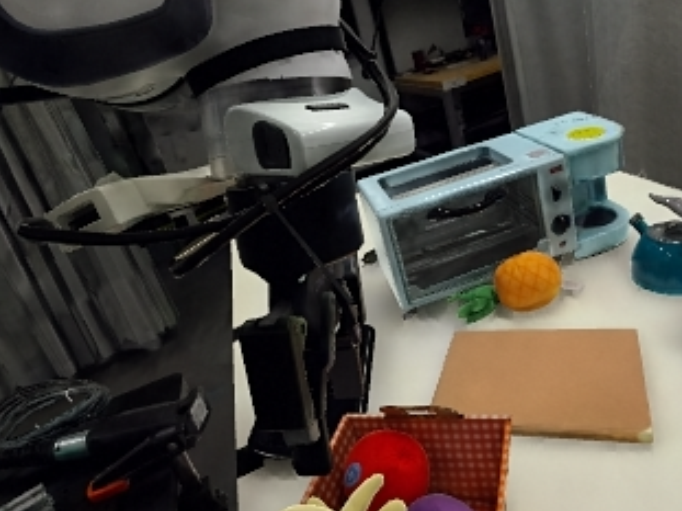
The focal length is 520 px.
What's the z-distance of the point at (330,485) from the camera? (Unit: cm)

52.9

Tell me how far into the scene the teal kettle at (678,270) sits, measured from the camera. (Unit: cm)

69.4

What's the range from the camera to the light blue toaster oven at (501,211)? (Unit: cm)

79.0

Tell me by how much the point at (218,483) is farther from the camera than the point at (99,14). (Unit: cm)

158.0

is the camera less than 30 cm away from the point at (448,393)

no

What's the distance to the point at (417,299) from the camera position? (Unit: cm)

83.7

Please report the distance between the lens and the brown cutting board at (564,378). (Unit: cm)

62.9

